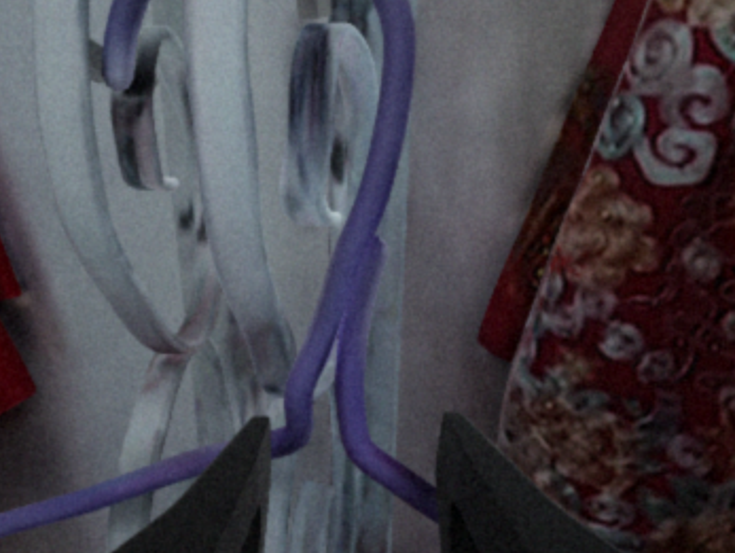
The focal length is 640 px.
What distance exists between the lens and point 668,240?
288 mm

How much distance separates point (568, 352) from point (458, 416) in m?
0.235

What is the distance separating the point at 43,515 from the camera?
0.134 m

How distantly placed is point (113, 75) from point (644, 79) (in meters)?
0.229

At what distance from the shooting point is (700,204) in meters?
0.282

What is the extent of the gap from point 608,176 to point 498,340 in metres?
0.153

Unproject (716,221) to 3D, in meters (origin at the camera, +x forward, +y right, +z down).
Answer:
(0.286, 0.150, -0.024)

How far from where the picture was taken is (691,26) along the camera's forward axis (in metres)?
0.255

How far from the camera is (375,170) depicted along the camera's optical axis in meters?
0.104

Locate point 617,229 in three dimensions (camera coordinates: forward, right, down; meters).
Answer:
(0.291, 0.110, -0.021)

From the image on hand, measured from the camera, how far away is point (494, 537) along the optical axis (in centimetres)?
7.5

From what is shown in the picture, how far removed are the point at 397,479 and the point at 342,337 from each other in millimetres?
28

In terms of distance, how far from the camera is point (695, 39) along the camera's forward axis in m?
0.256

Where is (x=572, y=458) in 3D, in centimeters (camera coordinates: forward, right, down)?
(34.1, 10.7, 9.6)

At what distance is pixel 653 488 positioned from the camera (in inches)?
13.15

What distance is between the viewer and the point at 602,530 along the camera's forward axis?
0.349 meters
